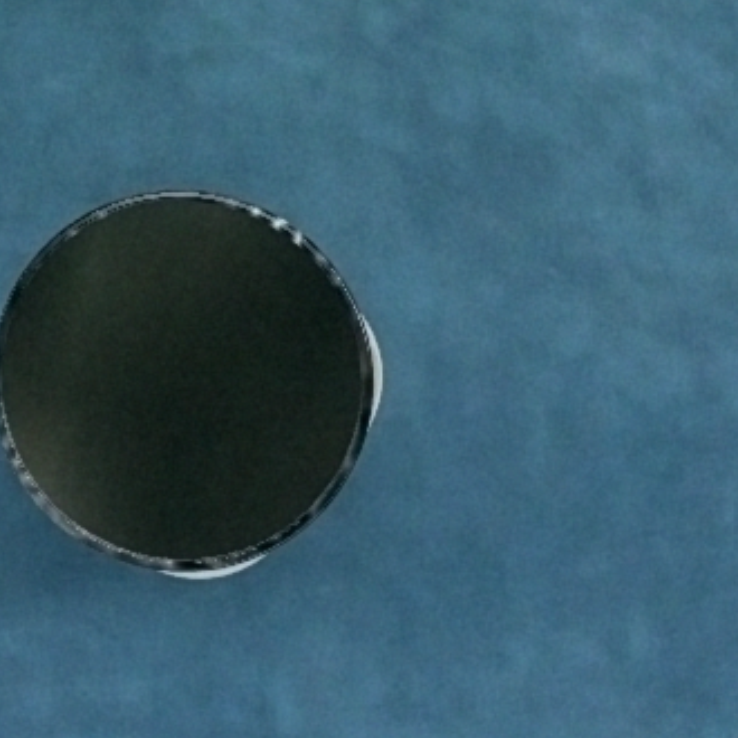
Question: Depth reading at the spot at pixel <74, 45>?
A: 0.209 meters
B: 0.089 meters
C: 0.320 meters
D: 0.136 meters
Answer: A: 0.209 meters

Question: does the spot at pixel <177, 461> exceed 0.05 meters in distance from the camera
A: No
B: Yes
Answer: B: Yes

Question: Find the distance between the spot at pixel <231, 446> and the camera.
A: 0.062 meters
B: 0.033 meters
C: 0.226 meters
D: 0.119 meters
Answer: D: 0.119 meters

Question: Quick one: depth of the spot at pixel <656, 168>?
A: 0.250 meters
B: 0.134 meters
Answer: A: 0.250 meters

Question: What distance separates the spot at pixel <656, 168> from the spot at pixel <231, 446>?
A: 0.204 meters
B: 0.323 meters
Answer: A: 0.204 meters

